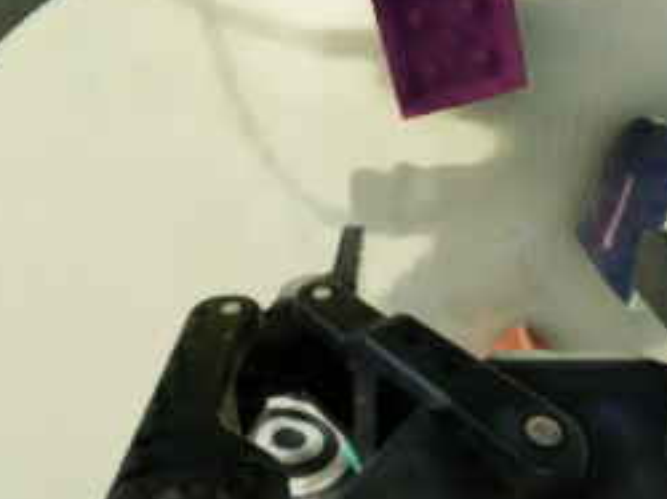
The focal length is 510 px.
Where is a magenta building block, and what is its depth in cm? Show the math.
Position in the image: (430, 49)
Edge pixels: (384, 52), (517, 17)
Span in the image = √((517 − 384)² + (52 − 17)²) = 138 px
Actual span ≈ 5.4 cm
Depth = focal length × actual span ÷ span in the image = 510 × 5.4 ÷ 138 = 20.0 cm
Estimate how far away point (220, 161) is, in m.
0.272
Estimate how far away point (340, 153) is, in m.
0.274
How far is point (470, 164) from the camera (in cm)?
27.9
